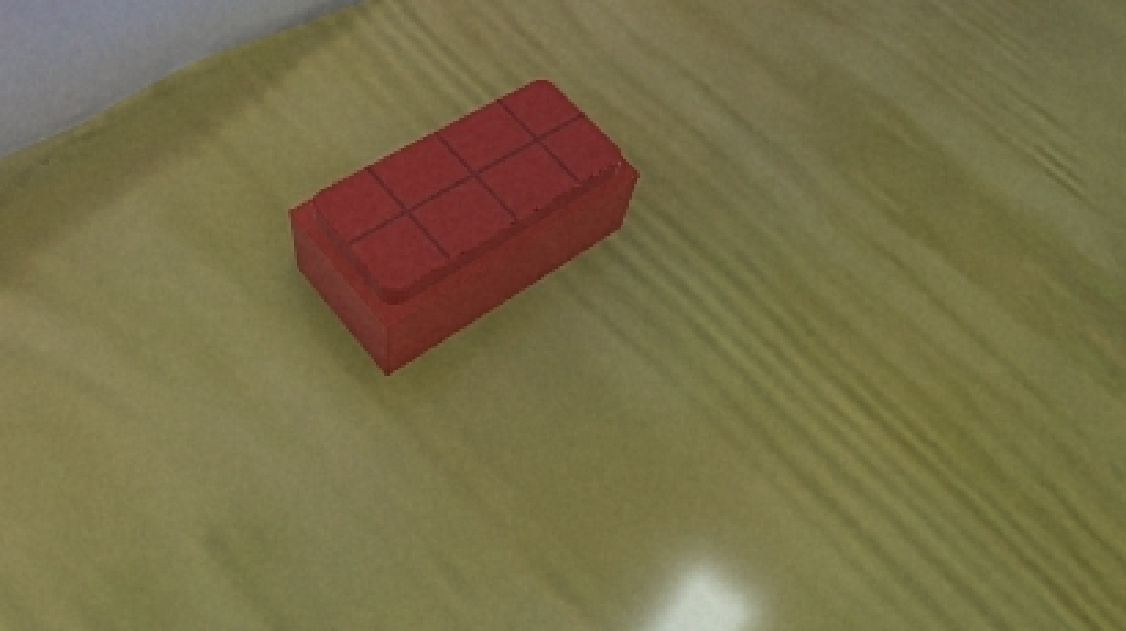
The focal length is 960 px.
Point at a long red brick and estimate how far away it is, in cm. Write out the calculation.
Pixel: (462, 182)
Edge pixels: (325, 301), (598, 128)
Size in the image = √((598 - 325)² + (301 - 128)²) = 323 px
True size ≈ 6.5 cm
Distance from the camera = focal length × true size / size in the image = 960 × 6.5 / 323 = 19.3 cm
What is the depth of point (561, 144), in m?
0.19
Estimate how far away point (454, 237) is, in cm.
17.8
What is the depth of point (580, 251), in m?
0.21
